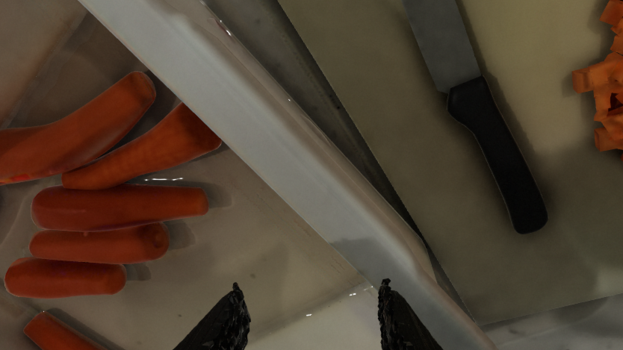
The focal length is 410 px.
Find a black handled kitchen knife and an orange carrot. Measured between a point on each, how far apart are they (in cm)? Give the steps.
Black handled kitchen knife: at (490, 129), depth: about 18.6 cm
Orange carrot: at (102, 209), depth: about 24.9 cm
Difference across the image: about 21.5 cm
Depth difference = 24.9 - 18.6 = 6.3 cm
Straight-line distance = sqrt(difference across the image^2 + depth difference^2) = sqrt(21.5^2 + 6.3^2) = 22.4 cm
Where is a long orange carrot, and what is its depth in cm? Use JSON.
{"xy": [110, 118], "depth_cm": 21.9}
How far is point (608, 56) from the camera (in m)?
0.166
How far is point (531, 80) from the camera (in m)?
0.183
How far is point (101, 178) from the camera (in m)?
0.246
